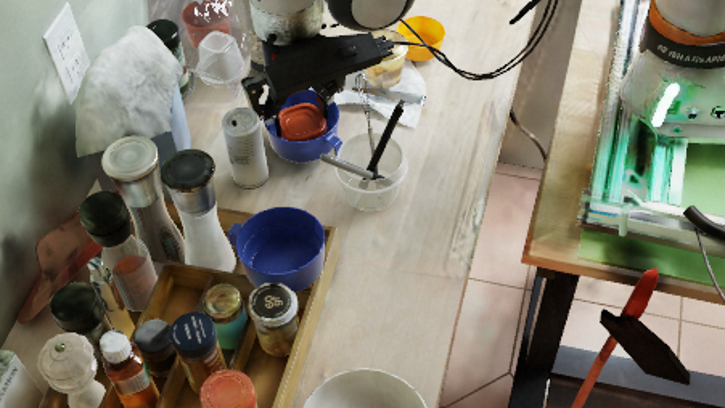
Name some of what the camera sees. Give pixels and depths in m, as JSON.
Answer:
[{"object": "white tin", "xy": [0, 381], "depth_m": 0.930}, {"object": "salt grinder", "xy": [212, 246], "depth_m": 1.089}, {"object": "white canister", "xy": [246, 151], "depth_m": 1.184}]

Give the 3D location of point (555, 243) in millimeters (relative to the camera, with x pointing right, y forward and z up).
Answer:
(259, 1231, -53)

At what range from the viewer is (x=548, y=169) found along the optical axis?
1.315m

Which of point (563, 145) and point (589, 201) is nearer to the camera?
point (589, 201)

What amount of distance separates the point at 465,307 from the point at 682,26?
3.623 ft

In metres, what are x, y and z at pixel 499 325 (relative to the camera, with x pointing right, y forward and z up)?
(0.321, 2.142, -0.286)

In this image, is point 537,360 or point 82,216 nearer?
point 82,216

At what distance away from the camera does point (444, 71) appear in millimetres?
1381

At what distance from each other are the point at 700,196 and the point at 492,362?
90.8 cm

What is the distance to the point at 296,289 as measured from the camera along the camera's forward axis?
105.2 centimetres

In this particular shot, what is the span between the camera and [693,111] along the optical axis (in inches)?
49.78

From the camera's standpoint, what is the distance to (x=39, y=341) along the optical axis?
3.584ft

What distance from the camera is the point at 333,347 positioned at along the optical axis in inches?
42.43

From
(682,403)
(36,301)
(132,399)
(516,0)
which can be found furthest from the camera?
(682,403)

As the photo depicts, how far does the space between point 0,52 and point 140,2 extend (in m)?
0.353

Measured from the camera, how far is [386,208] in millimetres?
1214

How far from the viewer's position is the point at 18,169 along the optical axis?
3.488 feet

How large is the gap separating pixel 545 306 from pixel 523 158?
0.726m
